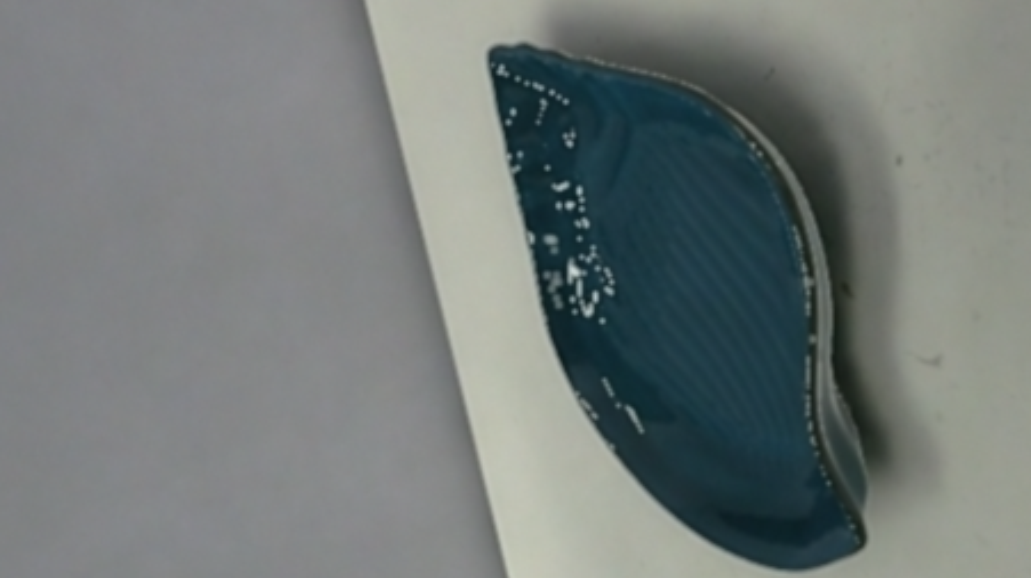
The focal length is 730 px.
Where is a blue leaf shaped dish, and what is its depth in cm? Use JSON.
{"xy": [707, 339], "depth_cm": 26.9}
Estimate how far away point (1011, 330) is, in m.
0.176
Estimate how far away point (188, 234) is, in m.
0.478
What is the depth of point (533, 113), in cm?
30.2
